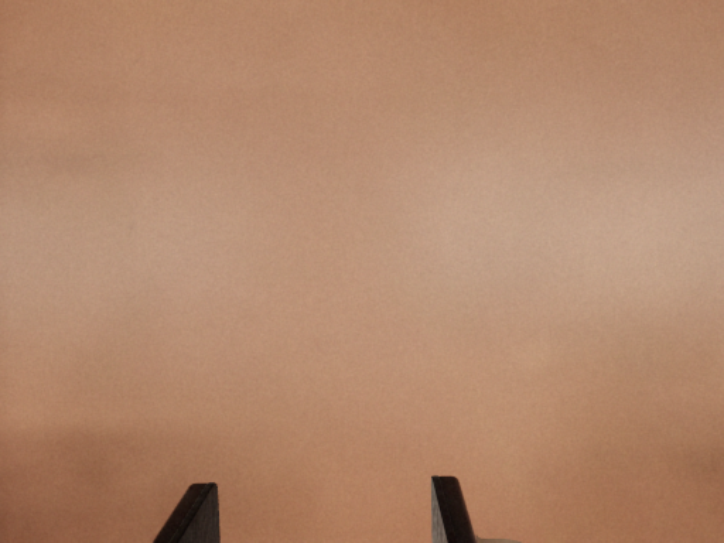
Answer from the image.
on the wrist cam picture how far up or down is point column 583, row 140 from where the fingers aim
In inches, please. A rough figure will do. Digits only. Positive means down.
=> -6
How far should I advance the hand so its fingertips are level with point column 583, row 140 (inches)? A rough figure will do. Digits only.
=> 13
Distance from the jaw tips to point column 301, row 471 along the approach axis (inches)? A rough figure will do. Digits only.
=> 12
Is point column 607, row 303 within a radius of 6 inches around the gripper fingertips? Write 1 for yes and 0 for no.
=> 0
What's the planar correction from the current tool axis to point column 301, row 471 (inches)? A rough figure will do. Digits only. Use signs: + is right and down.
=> (-2, 5)
